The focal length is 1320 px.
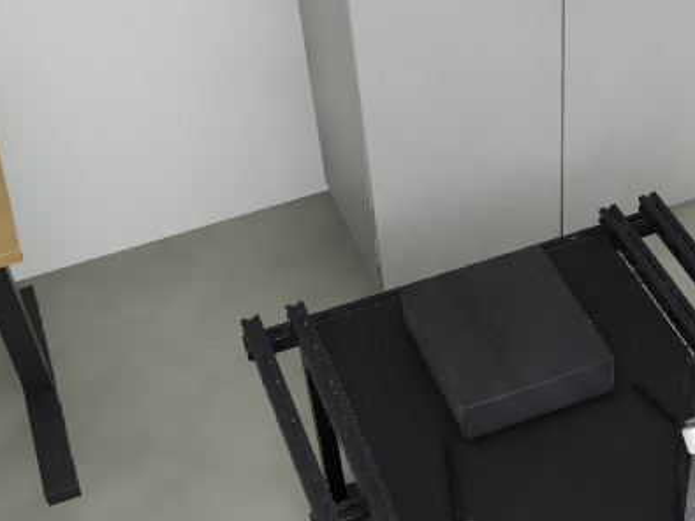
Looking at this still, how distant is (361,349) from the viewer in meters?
2.009

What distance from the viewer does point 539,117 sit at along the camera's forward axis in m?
2.854

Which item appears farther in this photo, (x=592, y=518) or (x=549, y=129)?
(x=549, y=129)

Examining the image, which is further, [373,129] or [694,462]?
[373,129]

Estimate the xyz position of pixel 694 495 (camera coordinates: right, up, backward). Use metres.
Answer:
(0.357, -0.242, -1.353)

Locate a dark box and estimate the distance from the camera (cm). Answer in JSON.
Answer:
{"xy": [497, 333], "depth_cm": 190.8}

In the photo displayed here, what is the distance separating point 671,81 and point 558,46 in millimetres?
327

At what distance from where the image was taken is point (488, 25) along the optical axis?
8.702 feet

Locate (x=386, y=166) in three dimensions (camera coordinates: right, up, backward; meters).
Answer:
(0.082, 0.200, -2.807)

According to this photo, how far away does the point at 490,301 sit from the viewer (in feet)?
6.415

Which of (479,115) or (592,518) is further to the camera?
(479,115)

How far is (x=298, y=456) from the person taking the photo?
184.4 centimetres

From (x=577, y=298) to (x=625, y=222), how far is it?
168 mm

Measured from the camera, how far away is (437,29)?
2618mm

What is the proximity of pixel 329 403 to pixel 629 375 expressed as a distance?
1.433ft

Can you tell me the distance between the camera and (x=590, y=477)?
1793mm

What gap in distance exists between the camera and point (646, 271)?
202.9 centimetres

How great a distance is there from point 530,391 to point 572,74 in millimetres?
1153
